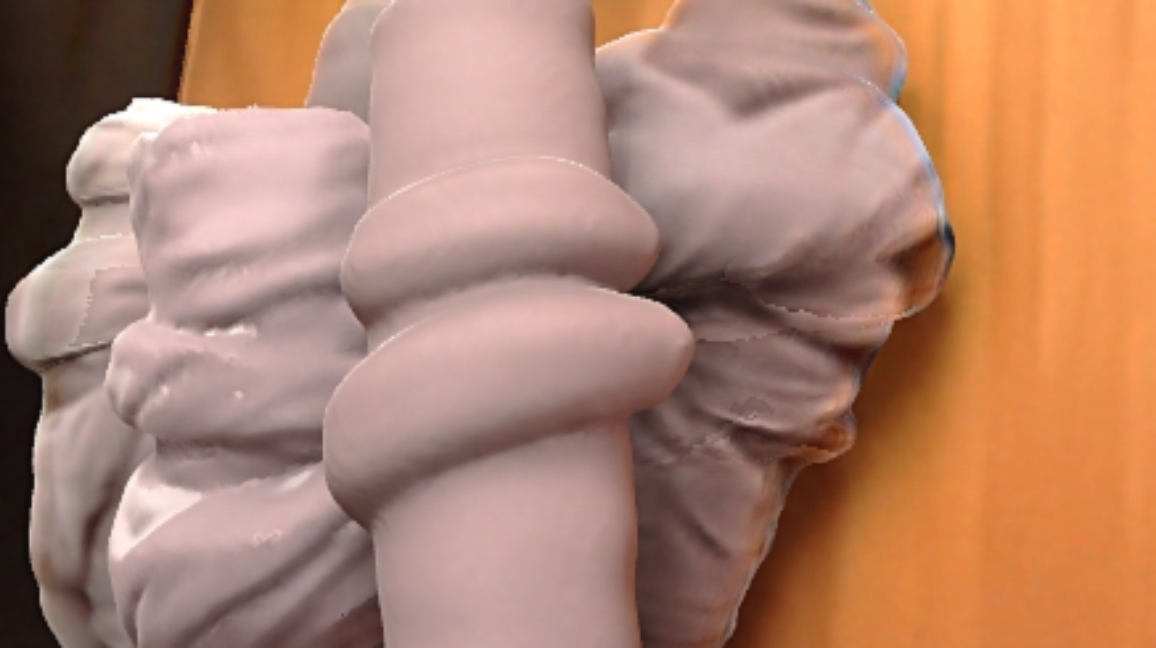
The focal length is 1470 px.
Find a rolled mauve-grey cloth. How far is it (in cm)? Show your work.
Location: (533, 630)
Edges: (325, 411), (631, 445)
Span in the image = sqrt((631 - 325)^2 + (445 - 411)^2) = 308 px
Real span: about 3.7 cm
Distance from the camera = focal length * real span / span in the image = 1470 * 3.7 / 308 = 17.7 cm
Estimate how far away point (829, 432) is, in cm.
20.4
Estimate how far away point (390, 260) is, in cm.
17.3
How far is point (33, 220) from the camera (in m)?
0.337
